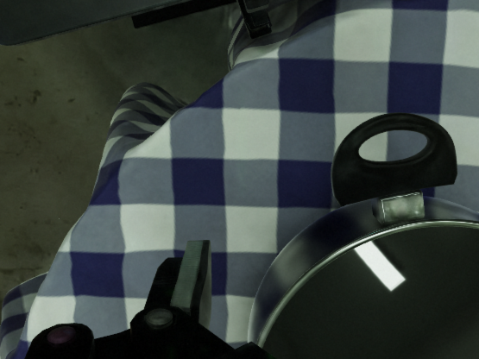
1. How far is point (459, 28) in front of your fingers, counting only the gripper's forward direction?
28.1 centimeters.
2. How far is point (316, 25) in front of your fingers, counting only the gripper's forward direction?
28.9 centimeters.
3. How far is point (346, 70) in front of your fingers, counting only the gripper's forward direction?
27.3 centimeters.
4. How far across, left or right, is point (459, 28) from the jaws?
Right: 13.0 centimeters.
